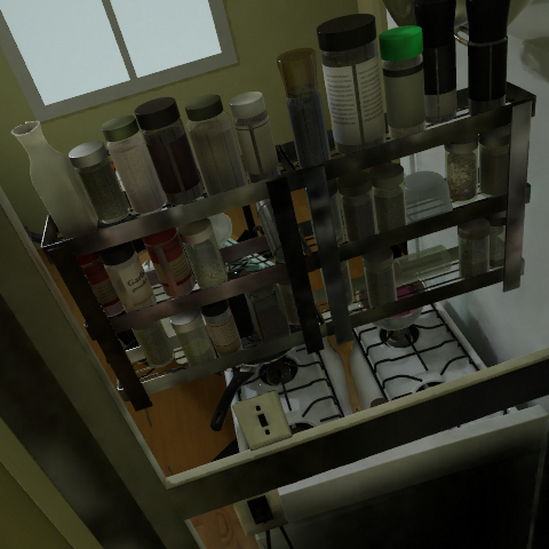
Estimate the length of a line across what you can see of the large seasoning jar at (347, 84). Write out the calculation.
Physical size ≈ 6.4 cm
Endpoints: (326, 88), (380, 79)
Apparent size = √((380 - 326)² + (88 - 79)²) = 55 px
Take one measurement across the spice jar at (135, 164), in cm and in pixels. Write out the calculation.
Physical size ≈ 4.3 cm
Endpoints: (117, 171), (151, 158)
Apparent size = √((151 - 117)² + (171 - 158)²) = 36 px
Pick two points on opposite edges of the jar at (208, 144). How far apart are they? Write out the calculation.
Physical size ≈ 5.1 cm
Endpoints: (193, 149), (235, 137)
Apparent size = √((235 - 193)² + (149 - 137)²) = 44 px
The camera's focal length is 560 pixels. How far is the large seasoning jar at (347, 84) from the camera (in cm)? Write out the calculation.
Distance from the camera = focal length × physical size / apparent size = 560 × 6.4 / 55 = 65.2 cm
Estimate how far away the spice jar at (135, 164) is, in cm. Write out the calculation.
Distance from the camera = focal length × physical size / apparent size = 560 × 4.3 / 36 = 66.9 cm
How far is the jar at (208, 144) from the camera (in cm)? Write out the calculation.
Distance from the camera = focal length × physical size / apparent size = 560 × 5.1 / 44 = 64.9 cm
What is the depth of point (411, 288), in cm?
147.5
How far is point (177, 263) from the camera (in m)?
0.732
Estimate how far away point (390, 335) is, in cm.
142.2
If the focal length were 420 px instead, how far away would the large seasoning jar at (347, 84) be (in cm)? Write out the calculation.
Distance from the camera = focal length × physical size / apparent size = 420 × 6.4 / 55 = 48.9 cm
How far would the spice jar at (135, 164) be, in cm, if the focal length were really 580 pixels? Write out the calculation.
Distance from the camera = focal length × physical size / apparent size = 580 × 4.3 / 36 = 69.3 cm
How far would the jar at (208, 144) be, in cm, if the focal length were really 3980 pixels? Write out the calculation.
Distance from the camera = focal length × physical size / apparent size = 3980 × 5.1 / 44 = 461.3 cm
